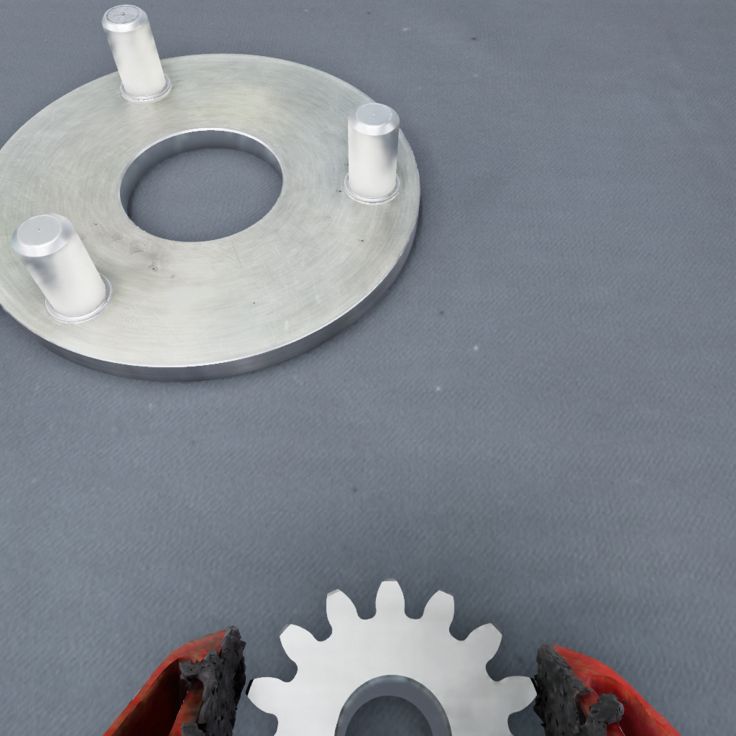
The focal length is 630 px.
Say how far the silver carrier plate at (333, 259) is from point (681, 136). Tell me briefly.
Close to 140 mm.
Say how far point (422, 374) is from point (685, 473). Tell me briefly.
Close to 70 mm.
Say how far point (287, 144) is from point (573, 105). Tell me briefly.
Close to 109 mm.
